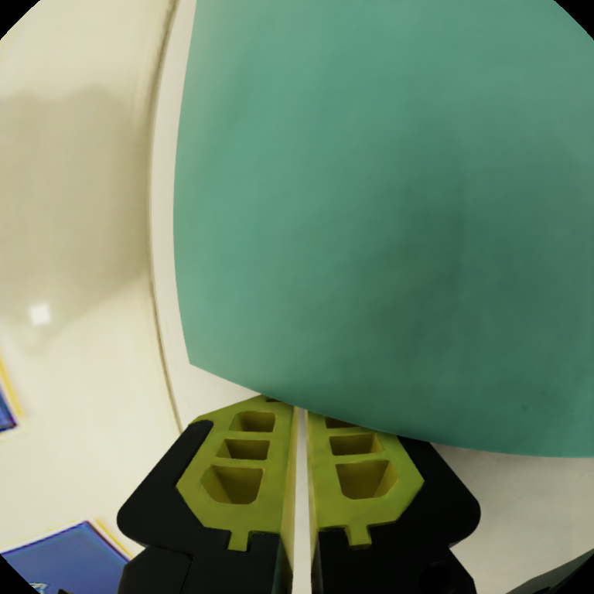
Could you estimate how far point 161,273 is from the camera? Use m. 0.154 metres.
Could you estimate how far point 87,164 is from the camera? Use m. 0.120 metres.
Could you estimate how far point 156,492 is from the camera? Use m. 0.033 metres.
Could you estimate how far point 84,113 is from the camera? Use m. 0.105 metres.
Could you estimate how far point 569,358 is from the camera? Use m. 0.028 metres.
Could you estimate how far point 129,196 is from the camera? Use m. 0.150 metres.
